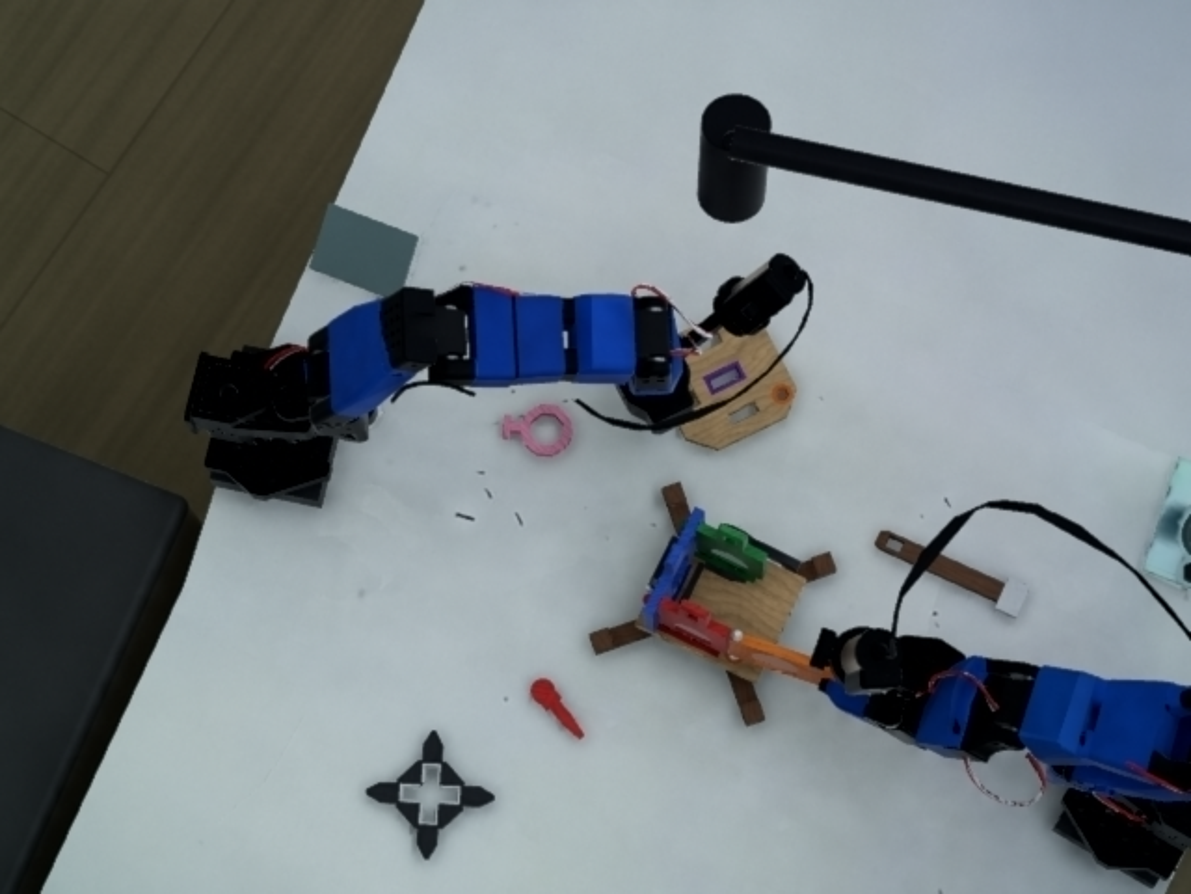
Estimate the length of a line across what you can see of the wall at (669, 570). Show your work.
Real size ≈ 8.4 cm
Edge pixels: (643, 621), (701, 510)
Size in the image = √((701 − 643)² + (621 − 510)²) = 125 px
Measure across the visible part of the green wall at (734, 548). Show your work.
Real size ≈ 5.2 cm
Edge pixels: (696, 530), (766, 563)
Size in the image = √((766 − 696)² + (563 − 530)²) = 77 px
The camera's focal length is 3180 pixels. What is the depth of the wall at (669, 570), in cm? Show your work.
Depth = focal length × real size ÷ size in the image = 3180 × 8.4 ÷ 125 = 213.7 cm
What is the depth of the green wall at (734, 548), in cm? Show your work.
Depth = focal length × real size ÷ size in the image = 3180 × 5.2 ÷ 77 = 214.8 cm
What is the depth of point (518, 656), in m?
2.193
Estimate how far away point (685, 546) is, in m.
2.125
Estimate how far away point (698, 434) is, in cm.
222.1
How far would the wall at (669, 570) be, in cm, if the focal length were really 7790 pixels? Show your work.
Depth = focal length × real size ÷ size in the image = 7790 × 8.4 ÷ 125 = 523.5 cm
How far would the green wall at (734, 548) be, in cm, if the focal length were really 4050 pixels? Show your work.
Depth = focal length × real size ÷ size in the image = 4050 × 5.2 ÷ 77 = 273.5 cm
